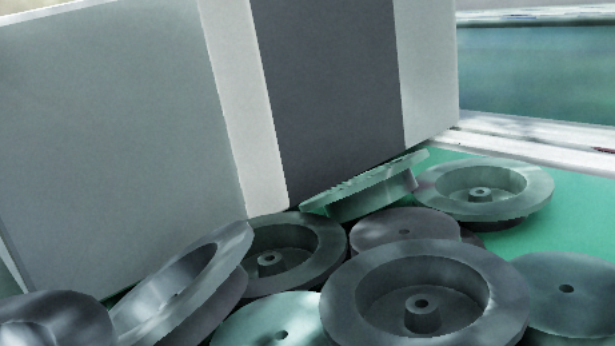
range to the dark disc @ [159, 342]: 8.6 cm
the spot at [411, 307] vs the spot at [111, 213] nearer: the spot at [411, 307]
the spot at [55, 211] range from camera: 11.7 cm
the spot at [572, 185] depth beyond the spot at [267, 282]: 3.9 cm
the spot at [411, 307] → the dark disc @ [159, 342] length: 4.8 cm
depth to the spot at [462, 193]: 15.4 cm
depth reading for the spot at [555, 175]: 15.9 cm
